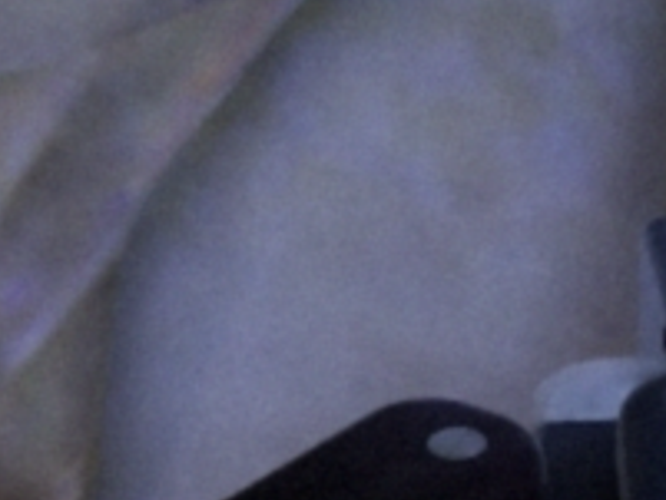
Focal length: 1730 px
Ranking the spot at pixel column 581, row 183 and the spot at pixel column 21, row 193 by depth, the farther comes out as the spot at pixel column 581, row 183.
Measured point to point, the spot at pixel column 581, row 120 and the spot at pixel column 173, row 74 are 0.04 m apart.
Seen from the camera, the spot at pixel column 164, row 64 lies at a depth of 0.15 m.
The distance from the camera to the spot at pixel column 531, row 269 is 0.18 m.
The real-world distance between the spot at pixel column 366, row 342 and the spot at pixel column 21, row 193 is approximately 0.05 m.
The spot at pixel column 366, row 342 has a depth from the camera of 0.19 m.
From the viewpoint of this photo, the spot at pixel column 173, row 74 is 0.16 m away.
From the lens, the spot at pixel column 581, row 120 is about 0.18 m away.
